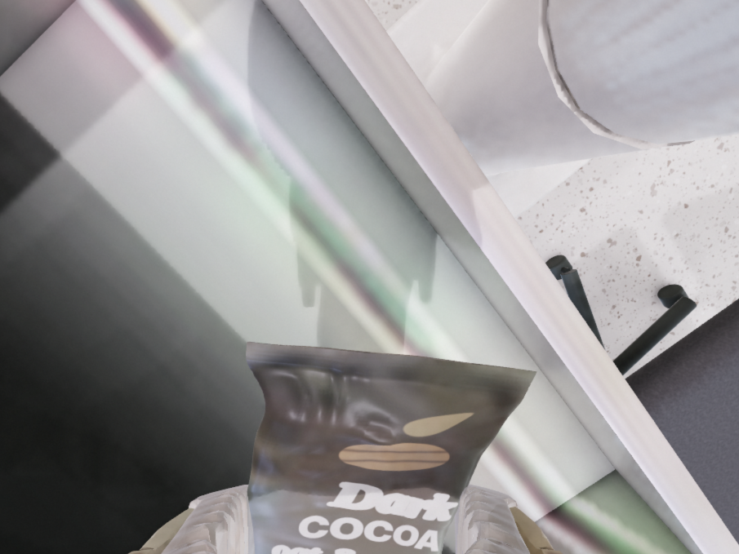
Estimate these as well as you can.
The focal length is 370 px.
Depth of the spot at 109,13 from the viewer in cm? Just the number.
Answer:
22.9
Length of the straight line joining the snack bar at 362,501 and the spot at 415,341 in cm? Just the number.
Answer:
18.7
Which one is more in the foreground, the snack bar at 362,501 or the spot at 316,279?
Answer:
snack bar at 362,501
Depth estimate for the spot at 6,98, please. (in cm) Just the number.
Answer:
23.9
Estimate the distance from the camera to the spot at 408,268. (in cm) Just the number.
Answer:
27.3
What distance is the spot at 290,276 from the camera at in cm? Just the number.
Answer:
27.2
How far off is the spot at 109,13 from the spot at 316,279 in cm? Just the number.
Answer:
20.5
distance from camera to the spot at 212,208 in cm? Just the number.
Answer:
25.9
